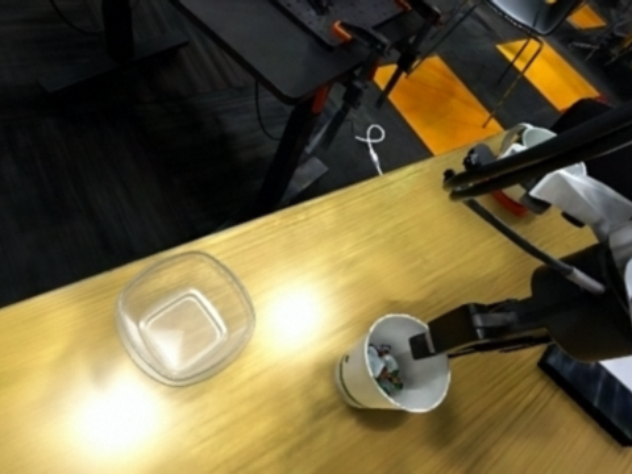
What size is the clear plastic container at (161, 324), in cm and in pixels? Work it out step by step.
True size: about 12.1 cm
Opposite edges: (130, 359), (238, 278)
Size in pixels = sqrt((238 - 130)^2 + (359 - 278)^2) = 135 px
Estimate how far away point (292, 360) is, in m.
0.434
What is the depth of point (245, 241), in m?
0.491
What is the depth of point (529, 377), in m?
0.513
